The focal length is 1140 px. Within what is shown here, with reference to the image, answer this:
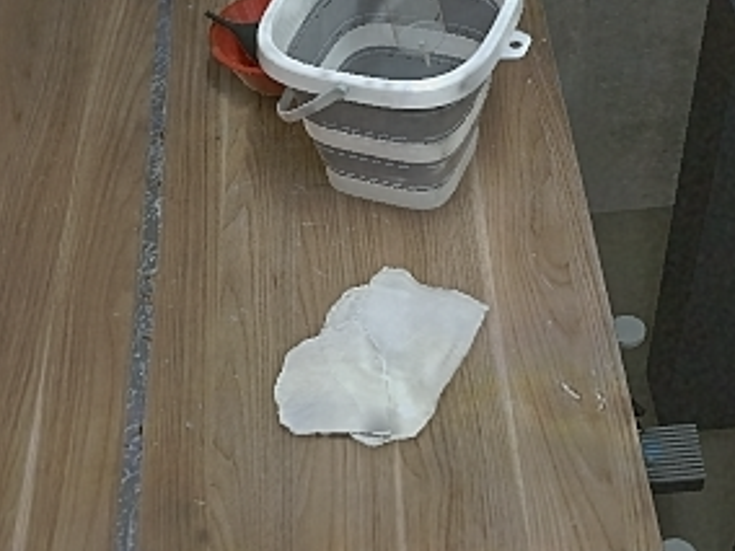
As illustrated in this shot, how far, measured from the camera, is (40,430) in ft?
3.553

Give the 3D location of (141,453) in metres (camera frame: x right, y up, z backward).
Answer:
(-0.212, -0.167, -1.054)

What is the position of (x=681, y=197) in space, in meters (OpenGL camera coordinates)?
(0.476, 0.116, -1.742)

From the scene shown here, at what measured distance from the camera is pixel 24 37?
1510 mm

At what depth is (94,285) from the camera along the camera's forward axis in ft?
3.948

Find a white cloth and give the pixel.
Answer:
(322, 389)

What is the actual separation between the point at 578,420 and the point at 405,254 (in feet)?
0.880

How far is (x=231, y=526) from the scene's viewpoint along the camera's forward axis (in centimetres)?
99.3

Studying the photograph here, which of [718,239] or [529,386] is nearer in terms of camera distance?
[529,386]

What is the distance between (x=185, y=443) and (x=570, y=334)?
383mm

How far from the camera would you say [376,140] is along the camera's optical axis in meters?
1.150

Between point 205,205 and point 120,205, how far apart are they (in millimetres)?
98

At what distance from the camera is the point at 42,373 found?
1130 millimetres

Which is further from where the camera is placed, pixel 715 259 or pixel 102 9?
pixel 715 259

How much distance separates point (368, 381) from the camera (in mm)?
1070

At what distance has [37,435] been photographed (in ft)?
3.540

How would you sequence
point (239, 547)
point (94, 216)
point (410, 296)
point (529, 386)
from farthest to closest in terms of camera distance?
point (94, 216) → point (410, 296) → point (529, 386) → point (239, 547)

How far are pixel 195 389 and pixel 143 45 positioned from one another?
1.841ft
